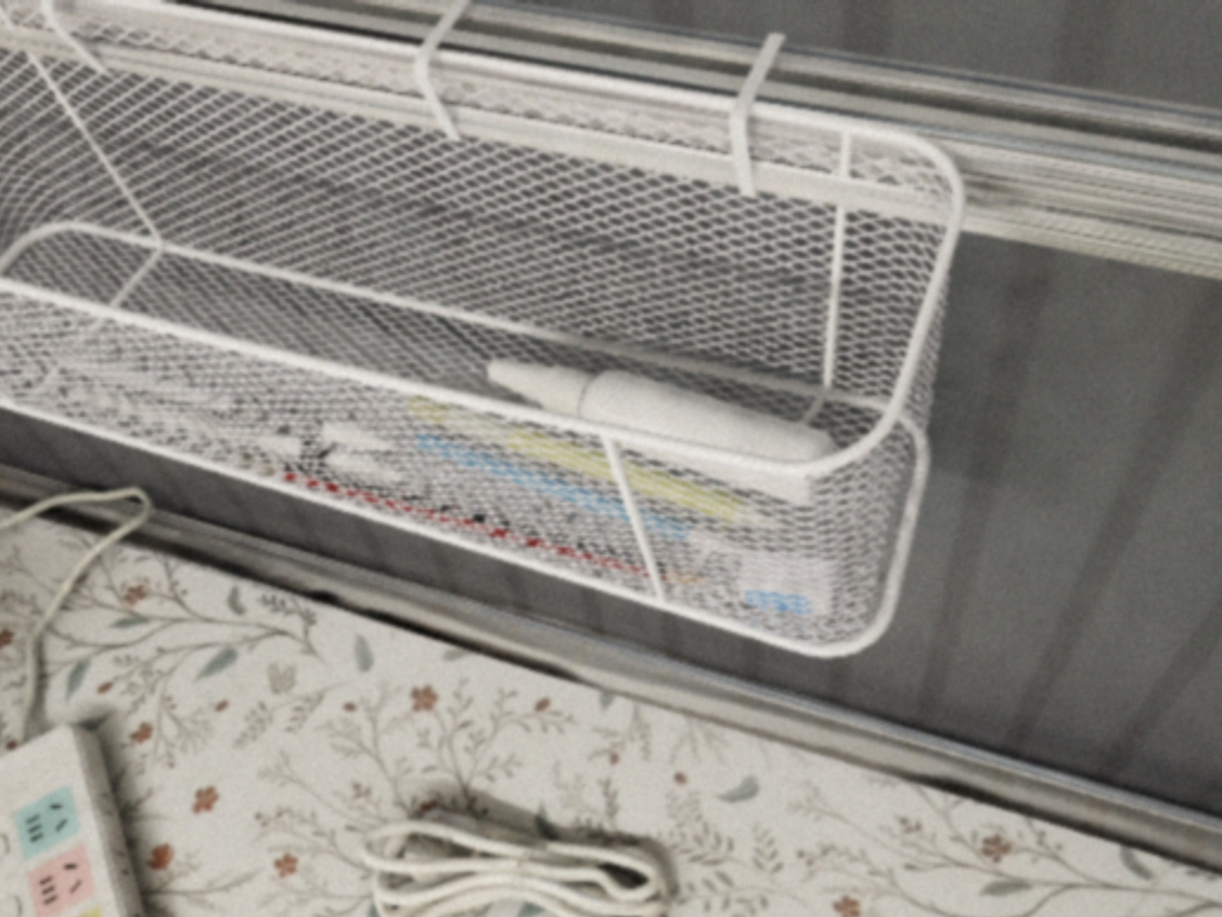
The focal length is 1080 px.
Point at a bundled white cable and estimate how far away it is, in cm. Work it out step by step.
Position in the image: (446, 851)
Edge pixels: (364, 861), (669, 888)
Size in the image = sqrt((669 - 364)^2 + (888 - 861)^2) = 306 px
Physical size ≈ 17.4 cm
Depth = focal length * physical size / size in the image = 1080 * 17.4 / 306 = 61.4 cm
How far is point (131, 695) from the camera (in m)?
0.728
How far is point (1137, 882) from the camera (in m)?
0.613
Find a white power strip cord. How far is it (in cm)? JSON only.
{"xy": [62, 498], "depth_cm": 82.2}
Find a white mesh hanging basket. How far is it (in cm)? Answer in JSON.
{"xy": [612, 437], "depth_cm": 25.0}
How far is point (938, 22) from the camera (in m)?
0.281
